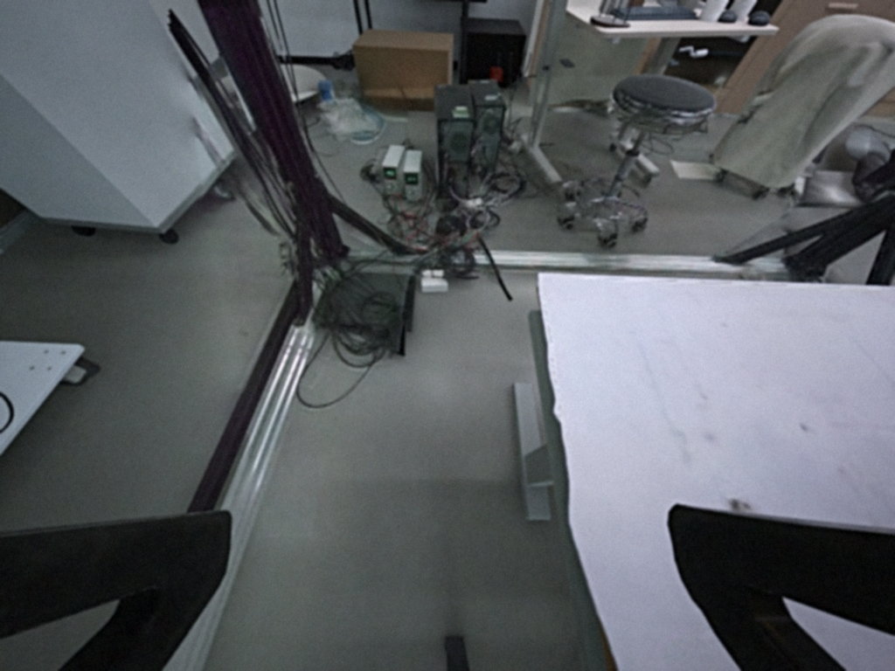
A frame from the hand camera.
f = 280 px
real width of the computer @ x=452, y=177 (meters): 0.17
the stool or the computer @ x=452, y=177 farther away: computer
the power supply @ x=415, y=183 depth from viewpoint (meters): 1.45
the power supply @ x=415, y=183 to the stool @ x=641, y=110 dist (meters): 0.97
